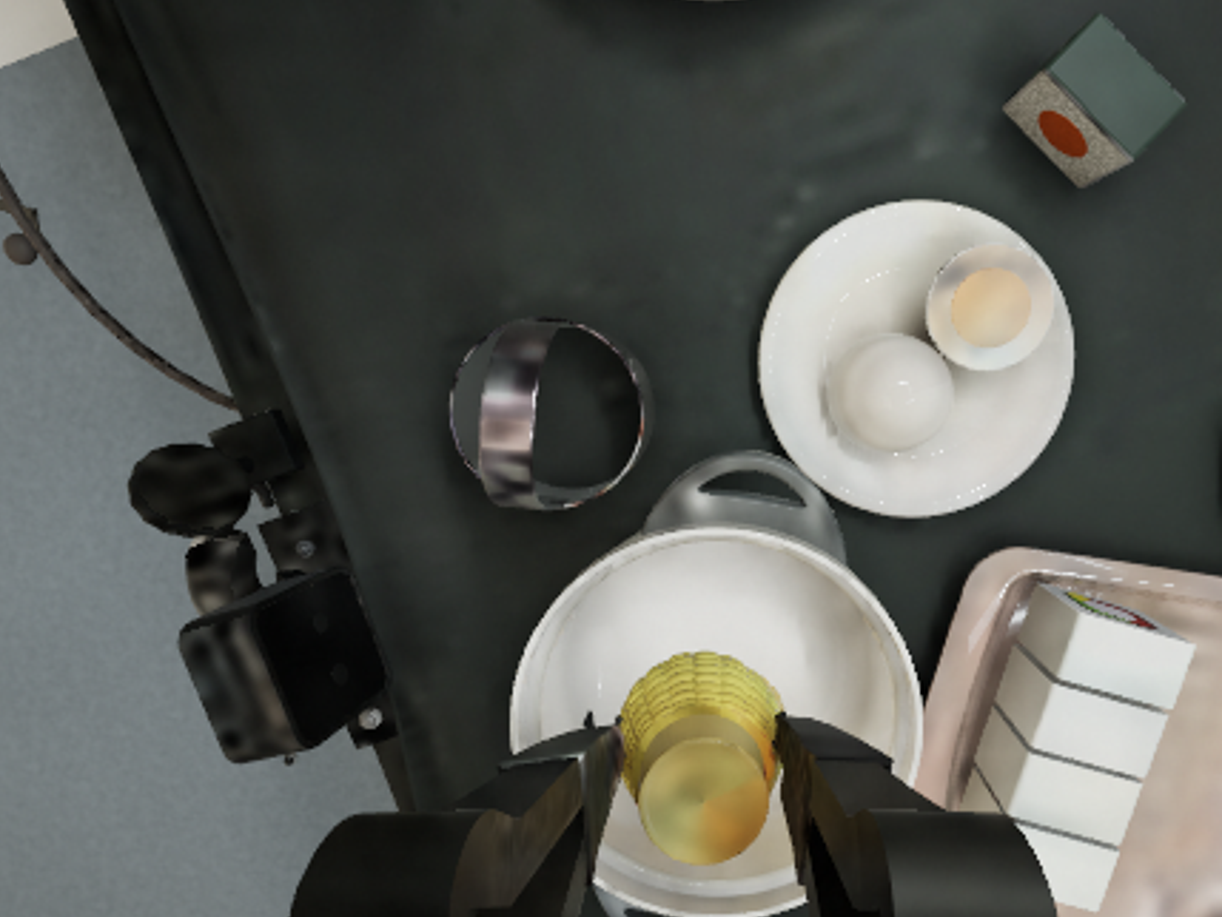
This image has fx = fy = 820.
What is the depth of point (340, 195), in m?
0.264
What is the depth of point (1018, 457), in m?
0.263
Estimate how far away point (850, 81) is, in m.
0.259
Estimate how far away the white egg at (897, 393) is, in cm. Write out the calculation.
Physical span: about 3.9 cm
Opposite edges: (826, 393), (953, 393)
Span in pixels = 953 - 826 = 127 px
Depth = focal length * physical span / span in pixels = 820 * 3.9 / 127 = 25.2 cm
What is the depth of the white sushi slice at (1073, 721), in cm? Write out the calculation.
Physical span: about 2.2 cm
Opposite edges: (1059, 754), (1090, 686)
Span in pixels = sqrt((1090 - 1059)^2 + (754 - 686)^2) = 75 px
Depth = focal length * physical span / span in pixels = 820 * 2.2 / 75 = 24.1 cm
